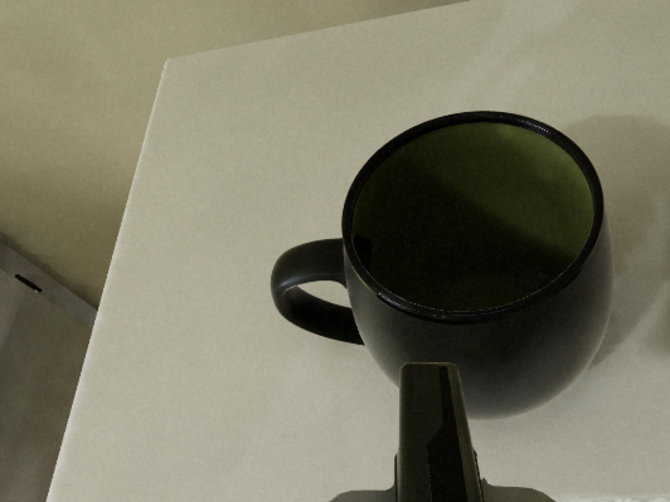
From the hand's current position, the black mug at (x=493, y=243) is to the right.
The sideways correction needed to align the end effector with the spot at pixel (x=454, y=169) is 19 mm right.
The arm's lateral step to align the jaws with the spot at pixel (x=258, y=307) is 83 mm left.
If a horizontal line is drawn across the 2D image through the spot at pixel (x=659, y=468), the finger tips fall above it.
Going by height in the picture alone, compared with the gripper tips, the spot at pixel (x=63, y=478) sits lower.
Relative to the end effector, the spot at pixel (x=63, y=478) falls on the left.
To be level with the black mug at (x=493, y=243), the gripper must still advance 170 mm.
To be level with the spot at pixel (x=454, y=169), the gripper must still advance 149 mm.
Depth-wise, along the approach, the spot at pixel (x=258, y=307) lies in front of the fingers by 184 mm.
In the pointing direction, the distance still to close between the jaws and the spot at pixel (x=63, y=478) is 113 mm.
